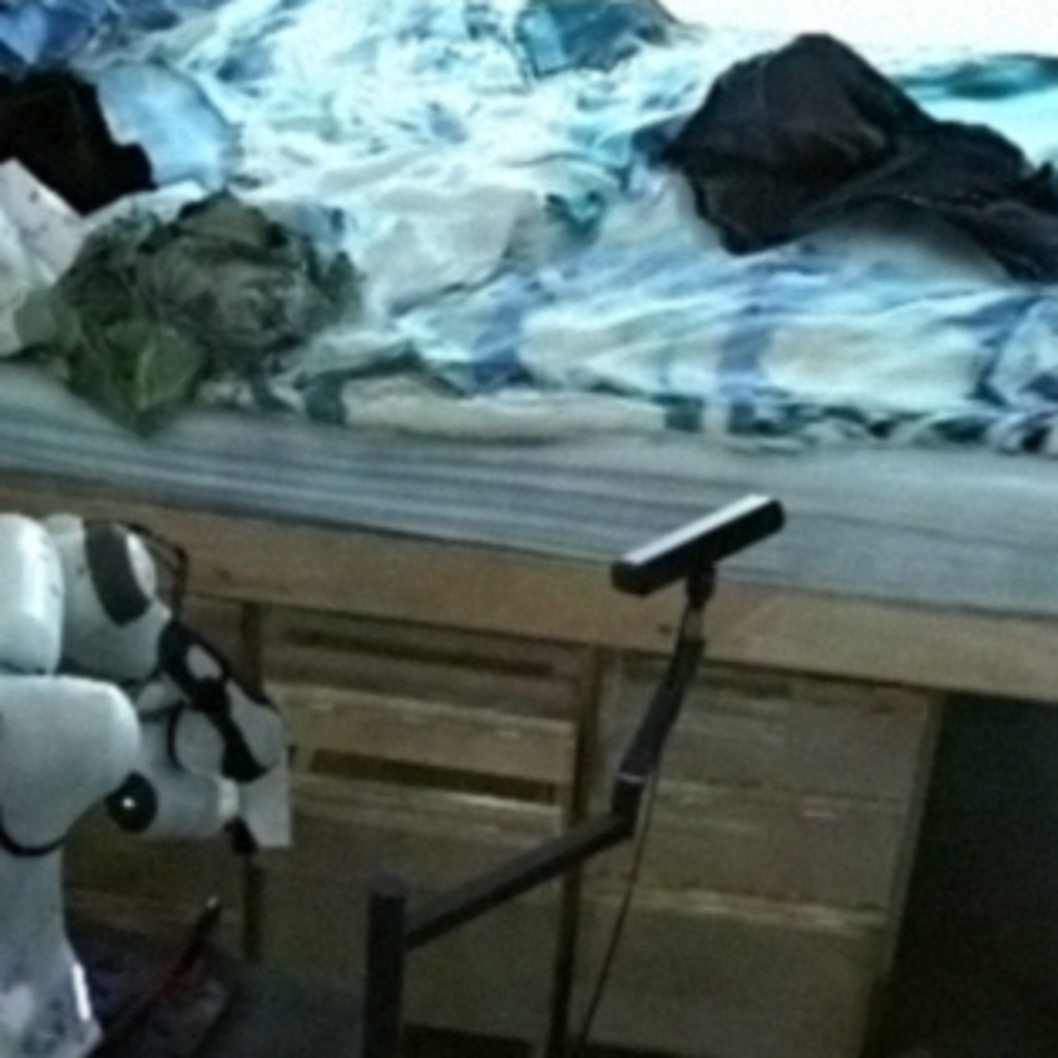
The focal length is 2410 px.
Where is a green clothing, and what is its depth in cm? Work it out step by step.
Pixel: (203, 290)
Opposite edges: (64, 383), (282, 225)
Span in pixels = sqrt((282 - 64)^2 + (383 - 225)^2) = 269 px
Real span ≈ 29.6 cm
Distance = focal length * real span / span in pixels = 2410 * 29.6 / 269 = 265.2 cm
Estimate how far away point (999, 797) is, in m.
3.931
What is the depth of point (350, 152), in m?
3.096
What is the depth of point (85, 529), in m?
2.426
